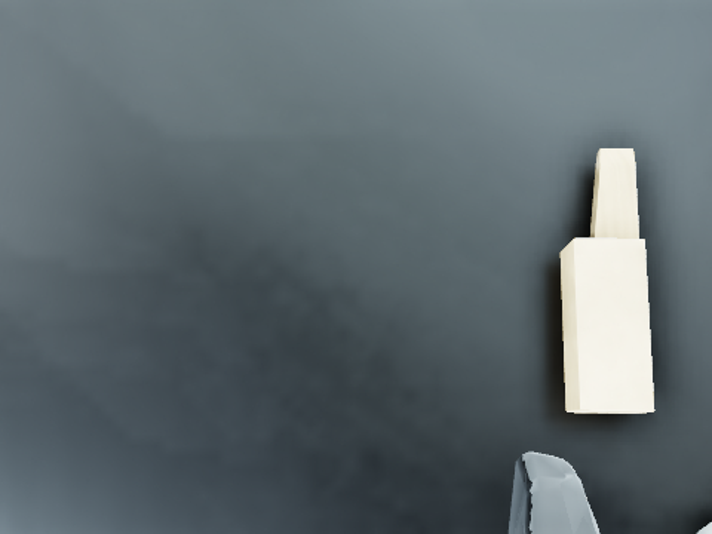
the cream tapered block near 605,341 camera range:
6.4 inches
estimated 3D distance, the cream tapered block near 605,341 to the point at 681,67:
2.6 inches
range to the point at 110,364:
6.9 inches
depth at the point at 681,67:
7.3 inches
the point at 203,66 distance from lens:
7.4 inches
